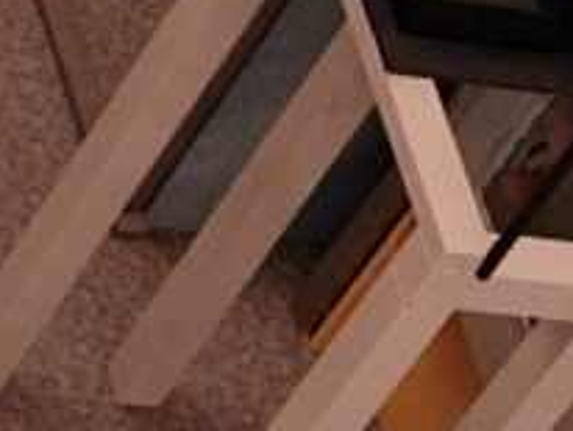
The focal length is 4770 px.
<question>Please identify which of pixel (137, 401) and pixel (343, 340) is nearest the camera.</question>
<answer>Pixel (343, 340).</answer>
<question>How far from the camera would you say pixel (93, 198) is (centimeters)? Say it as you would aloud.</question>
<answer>Three hundred seventy-four centimetres.</answer>
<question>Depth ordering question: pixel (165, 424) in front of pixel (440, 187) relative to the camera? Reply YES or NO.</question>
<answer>NO.</answer>
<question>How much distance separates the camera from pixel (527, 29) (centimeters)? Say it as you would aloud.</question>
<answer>Three hundred forty-two centimetres.</answer>
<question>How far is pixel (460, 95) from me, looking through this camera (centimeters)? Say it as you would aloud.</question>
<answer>Three hundred ninety-five centimetres.</answer>
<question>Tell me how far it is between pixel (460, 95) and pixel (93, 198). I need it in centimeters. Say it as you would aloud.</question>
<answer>Thirty-seven centimetres.</answer>
